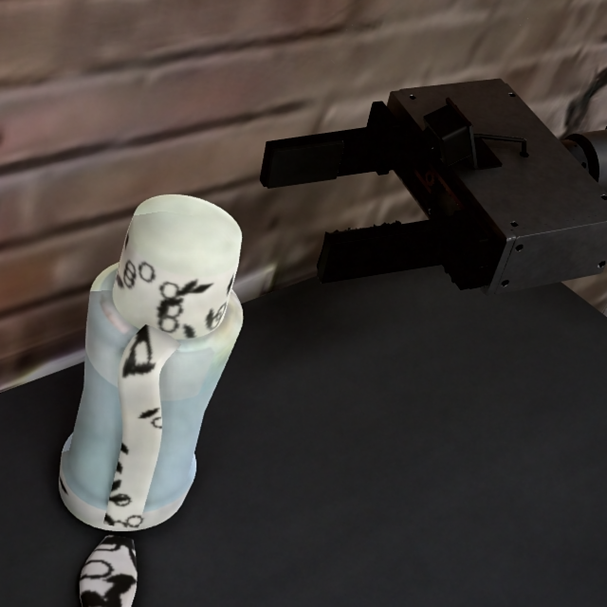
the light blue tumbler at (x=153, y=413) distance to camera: 24 in.
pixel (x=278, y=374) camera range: 34 in.
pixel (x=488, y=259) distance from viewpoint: 24 in.
